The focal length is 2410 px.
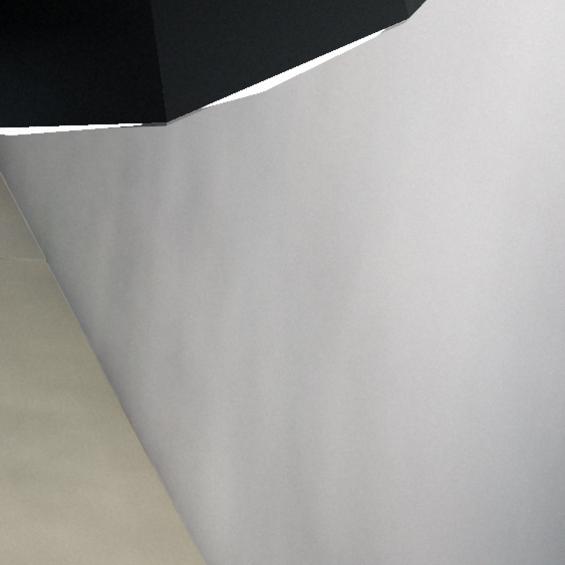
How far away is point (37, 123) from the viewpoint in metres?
1.150

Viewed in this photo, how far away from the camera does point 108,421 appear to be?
8.647 ft

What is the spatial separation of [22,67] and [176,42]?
0.238 feet

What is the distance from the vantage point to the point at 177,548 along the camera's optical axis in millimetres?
2303

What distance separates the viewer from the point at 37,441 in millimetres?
2541

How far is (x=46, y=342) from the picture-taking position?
2.885 meters

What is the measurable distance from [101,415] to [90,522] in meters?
0.328

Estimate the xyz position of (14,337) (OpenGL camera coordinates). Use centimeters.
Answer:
(-32.2, -6.6, -288.6)

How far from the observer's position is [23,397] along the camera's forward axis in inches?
105.19

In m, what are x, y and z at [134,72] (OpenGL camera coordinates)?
(-0.069, 0.098, -1.130)

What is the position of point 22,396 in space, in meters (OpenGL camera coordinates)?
(-0.290, -0.127, -2.675)

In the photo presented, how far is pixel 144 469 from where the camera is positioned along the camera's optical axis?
8.220ft

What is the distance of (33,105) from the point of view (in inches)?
44.91

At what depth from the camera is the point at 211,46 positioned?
1.133m
